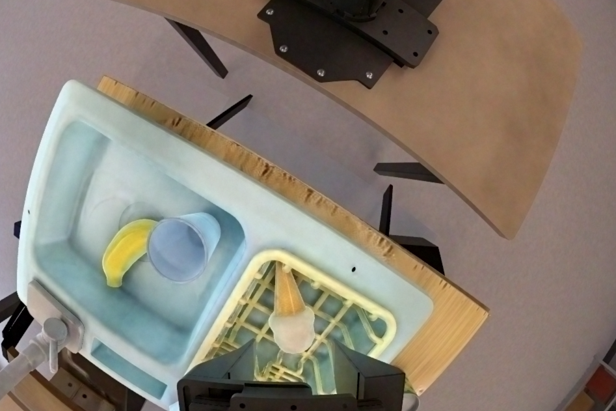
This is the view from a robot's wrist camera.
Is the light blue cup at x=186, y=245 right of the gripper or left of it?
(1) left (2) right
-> (1)
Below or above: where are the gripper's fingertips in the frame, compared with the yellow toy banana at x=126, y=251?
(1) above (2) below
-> (2)
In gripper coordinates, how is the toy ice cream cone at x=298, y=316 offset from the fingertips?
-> 0.003 m to the right, 0.017 m up and 0.036 m forward.
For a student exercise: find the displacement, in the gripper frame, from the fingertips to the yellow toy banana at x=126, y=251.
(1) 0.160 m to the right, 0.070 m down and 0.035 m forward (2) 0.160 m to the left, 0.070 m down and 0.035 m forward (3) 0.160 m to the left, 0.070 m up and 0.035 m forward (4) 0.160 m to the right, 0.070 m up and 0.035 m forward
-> (3)
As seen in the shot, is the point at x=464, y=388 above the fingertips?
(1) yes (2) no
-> (2)
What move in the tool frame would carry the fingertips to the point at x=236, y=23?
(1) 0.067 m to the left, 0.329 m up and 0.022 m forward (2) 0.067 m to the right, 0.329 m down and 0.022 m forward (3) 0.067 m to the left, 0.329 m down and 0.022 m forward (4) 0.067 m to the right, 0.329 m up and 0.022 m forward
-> (1)
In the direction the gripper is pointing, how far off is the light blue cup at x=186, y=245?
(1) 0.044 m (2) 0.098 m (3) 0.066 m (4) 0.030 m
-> (1)
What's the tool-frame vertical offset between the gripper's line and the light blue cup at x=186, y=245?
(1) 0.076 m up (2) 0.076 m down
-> (1)
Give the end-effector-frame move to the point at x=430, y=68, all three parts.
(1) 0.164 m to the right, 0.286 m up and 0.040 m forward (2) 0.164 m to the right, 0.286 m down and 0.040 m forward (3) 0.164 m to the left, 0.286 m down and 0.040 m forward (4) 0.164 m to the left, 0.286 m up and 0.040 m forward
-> (1)
